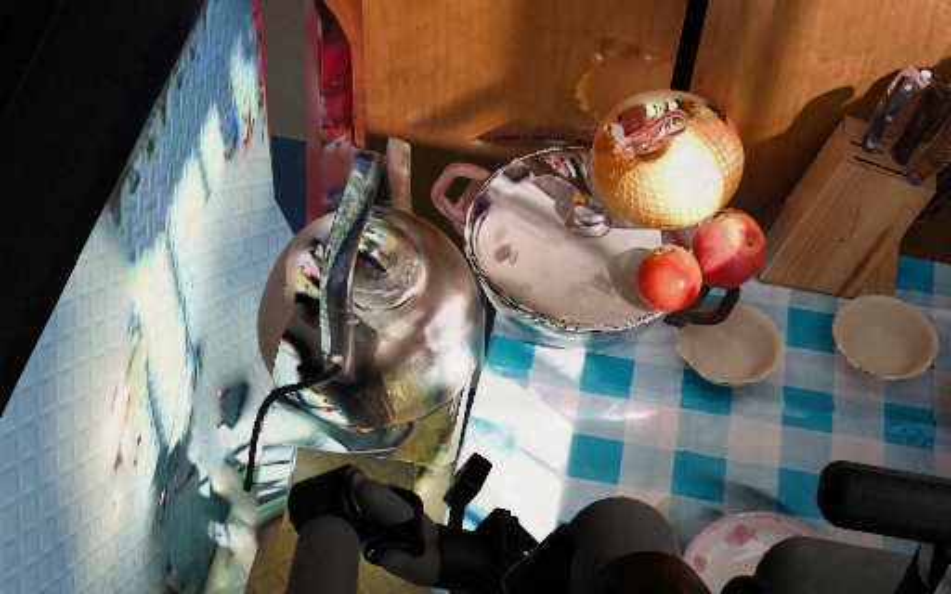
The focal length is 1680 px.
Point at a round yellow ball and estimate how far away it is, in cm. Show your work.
Location: (647, 147)
Edges: (590, 159), (744, 159)
Size in the image = 744 - 590 = 154 px
Actual size: about 16.4 cm
Distance from the camera = focal length * actual size / size in the image = 1680 * 16.4 / 154 = 178.9 cm
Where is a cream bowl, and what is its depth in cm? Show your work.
Location: (909, 349)
Edges: (834, 337), (937, 337)
Size in the image = 937 - 834 = 103 px
Actual size: about 11.4 cm
Distance from the camera = focal length * actual size / size in the image = 1680 * 11.4 / 103 = 185.9 cm
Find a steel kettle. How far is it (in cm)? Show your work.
Location: (441, 336)
Edges: (319, 219), (416, 419)
Size in the image = sqrt((416 - 319)^2 + (419 - 219)^2) = 222 px
Actual size: about 23.6 cm
Distance from the camera = focal length * actual size / size in the image = 1680 * 23.6 / 222 = 178.6 cm
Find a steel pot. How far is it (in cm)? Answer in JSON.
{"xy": [563, 338], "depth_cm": 179.0}
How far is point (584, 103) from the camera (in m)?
1.88
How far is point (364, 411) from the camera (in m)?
1.75
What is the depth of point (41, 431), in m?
1.48
